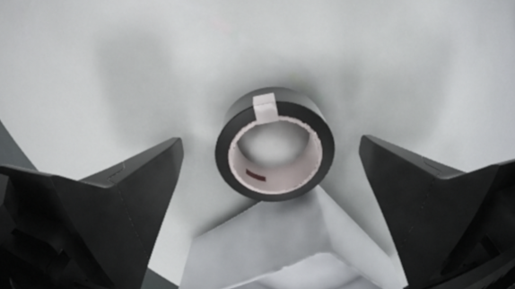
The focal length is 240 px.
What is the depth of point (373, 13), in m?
0.10
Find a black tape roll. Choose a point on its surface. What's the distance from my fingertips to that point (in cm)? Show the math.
Where the fingertips would meet: pixel (273, 147), depth ≈ 11.2 cm
Black tape roll: pixel (252, 107), depth ≈ 9.5 cm
Ahead = object depth − fingertip depth = 9.5 − 11.2 = -1.7 cm
Right of the fingertips ≈ -1.0 cm
Down from the fingertips ≈ -1.8 cm
Distance = √(ahead² + right² + down²) = √((-1.7)² + (-1.0)² + (-1.8)²) = 2.7 cm
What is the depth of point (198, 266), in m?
0.13
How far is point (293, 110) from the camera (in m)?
0.10
